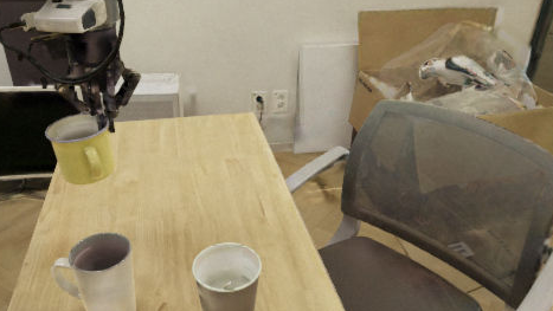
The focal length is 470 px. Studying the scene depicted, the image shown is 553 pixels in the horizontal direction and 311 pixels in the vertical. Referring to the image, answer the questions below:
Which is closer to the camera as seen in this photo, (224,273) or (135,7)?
(224,273)

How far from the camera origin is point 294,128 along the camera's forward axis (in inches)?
98.40

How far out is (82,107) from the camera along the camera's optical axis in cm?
71.8

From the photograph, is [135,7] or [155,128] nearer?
[155,128]

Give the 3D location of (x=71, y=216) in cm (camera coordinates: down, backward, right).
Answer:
(12.1, -92.5, -40.8)

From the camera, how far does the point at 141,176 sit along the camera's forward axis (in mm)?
1060

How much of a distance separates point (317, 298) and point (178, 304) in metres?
0.223

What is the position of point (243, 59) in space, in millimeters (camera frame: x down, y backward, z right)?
(-467, -2277, -165)

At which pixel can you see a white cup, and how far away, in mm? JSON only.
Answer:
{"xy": [104, 285], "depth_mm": 636}

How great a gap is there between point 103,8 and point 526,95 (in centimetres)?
203.1

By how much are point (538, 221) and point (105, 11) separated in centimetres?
84.7

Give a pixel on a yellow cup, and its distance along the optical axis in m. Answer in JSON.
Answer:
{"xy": [74, 147], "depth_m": 0.709}

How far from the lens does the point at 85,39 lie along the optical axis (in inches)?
26.17

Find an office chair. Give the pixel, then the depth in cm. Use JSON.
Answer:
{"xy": [506, 226], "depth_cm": 96.7}

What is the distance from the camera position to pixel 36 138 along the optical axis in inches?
78.45

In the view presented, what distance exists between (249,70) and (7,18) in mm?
1070

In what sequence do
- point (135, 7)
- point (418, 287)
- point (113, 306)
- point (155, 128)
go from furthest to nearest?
point (135, 7)
point (155, 128)
point (418, 287)
point (113, 306)

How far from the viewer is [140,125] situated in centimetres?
128.3

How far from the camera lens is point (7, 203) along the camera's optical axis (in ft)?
6.827

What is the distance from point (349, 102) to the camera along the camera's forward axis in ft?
8.082
